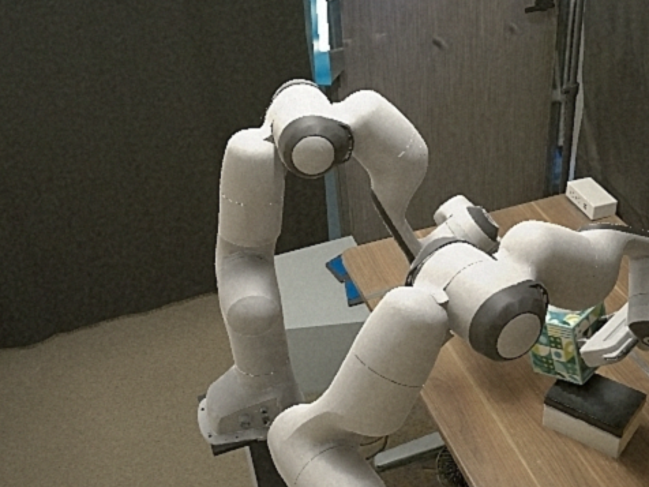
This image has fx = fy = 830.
Input: From the camera's point of view, is the white power outlet box located at x=588, y=193 more than 5 feet away? True or false?
Output: true
Input: Verify: the surface at x=558, y=397 has smaller depth from the camera than the surface at x=218, y=178. True or false?
Output: true
Input: Estimate depth: the surface at x=428, y=48. [feet] Leave out the unit.
Output: 10.7
Input: What's the depth to the surface at x=213, y=403, in feet? Leave out the unit.
Output: 5.5
Input: depth from camera for the surface at x=421, y=444
[feet] Leave out the unit.
Output: 8.8
Input: How far is the surface at x=314, y=310 from where the picture was taken, in feet? Leave out the unit.
Output: 9.4
Input: Say the depth of the surface at x=532, y=259. [feet] Leave out the unit.
Output: 3.5
